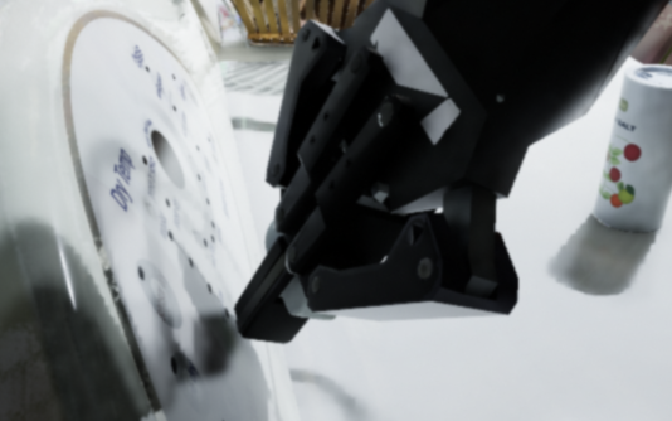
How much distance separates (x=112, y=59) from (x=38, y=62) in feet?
0.23

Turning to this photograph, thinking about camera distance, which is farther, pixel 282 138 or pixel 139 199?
pixel 282 138

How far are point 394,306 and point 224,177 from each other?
0.753ft

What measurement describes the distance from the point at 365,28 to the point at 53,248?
0.12 m

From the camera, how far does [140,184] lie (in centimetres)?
22.7

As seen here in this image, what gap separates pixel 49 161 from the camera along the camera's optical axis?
0.18m

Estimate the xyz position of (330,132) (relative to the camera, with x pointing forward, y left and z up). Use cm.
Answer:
(21.3, 0.2, 2.3)

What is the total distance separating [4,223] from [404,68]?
0.11m

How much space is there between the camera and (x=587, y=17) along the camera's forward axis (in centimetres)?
16.1

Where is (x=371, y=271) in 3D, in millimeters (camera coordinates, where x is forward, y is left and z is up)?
(185, -9, -16)

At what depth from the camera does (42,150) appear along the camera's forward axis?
178 mm

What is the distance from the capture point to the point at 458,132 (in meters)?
0.17

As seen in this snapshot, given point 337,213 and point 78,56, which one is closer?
point 337,213

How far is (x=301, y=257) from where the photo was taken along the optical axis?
8.55 inches

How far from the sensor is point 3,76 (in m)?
0.20

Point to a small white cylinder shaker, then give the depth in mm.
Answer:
(639, 153), 409 mm

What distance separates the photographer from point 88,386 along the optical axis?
13.6cm

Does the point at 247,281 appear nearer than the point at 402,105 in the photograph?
No
